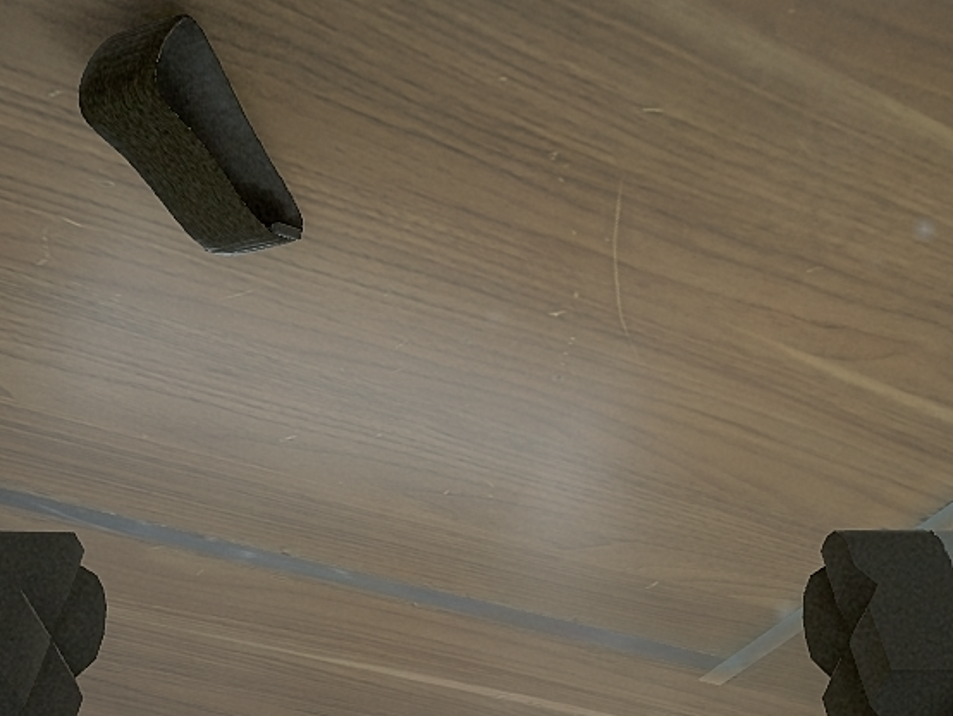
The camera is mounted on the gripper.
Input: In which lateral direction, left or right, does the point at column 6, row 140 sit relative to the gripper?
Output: left
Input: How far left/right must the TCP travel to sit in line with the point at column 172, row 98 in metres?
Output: left by 0.099 m
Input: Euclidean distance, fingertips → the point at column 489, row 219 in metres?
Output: 0.251 m
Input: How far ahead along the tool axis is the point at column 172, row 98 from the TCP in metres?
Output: 0.223 m
